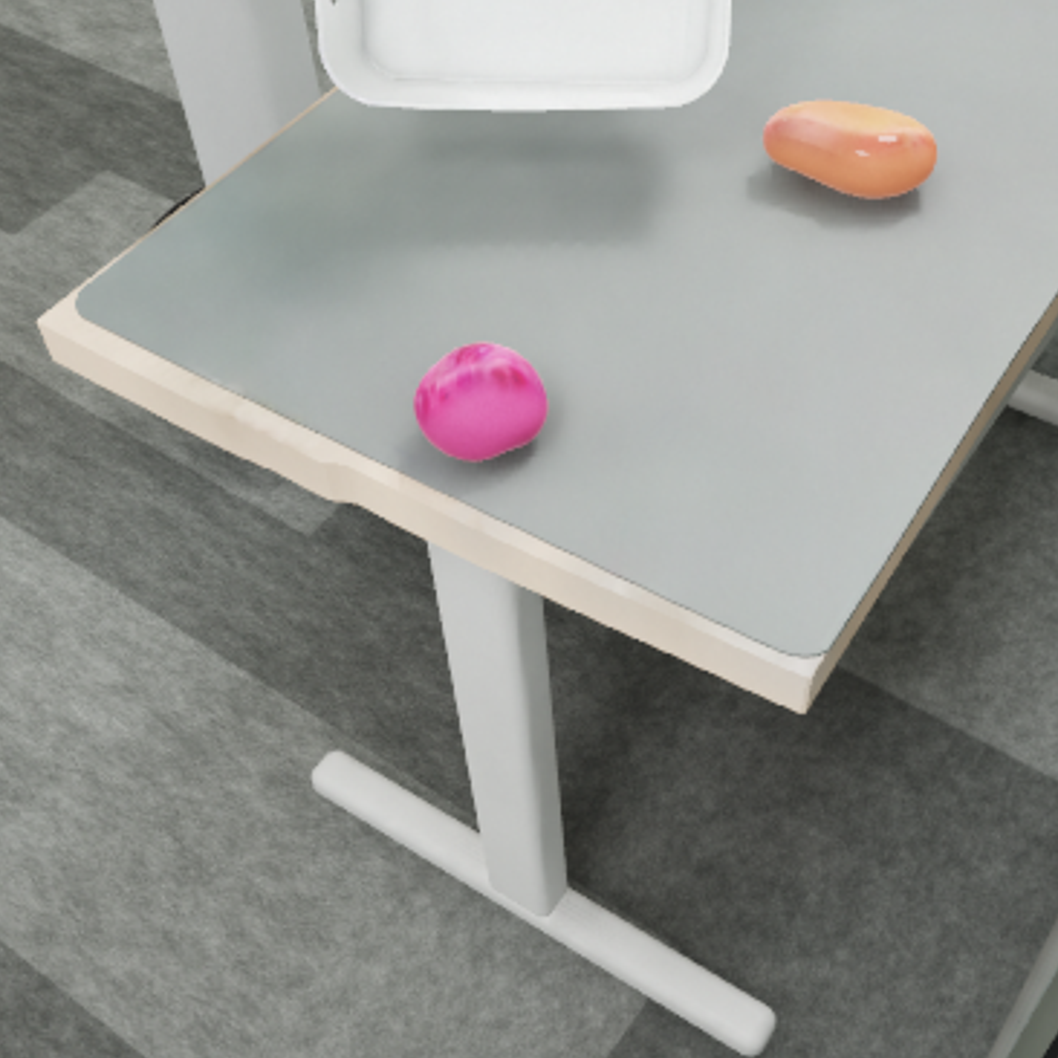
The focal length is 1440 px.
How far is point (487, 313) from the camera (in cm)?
101.0
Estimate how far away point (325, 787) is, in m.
1.641
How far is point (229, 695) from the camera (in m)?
1.776
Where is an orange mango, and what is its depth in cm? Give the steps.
Pixel: (842, 151)
Endpoints: (763, 130), (933, 165)
Apparent size = sqrt((933 - 763)^2 + (165 - 130)^2) = 174 px
True size ≈ 12.5 cm
Distance from the camera = focal length * true size / apparent size = 1440 * 12.5 / 174 = 103.4 cm
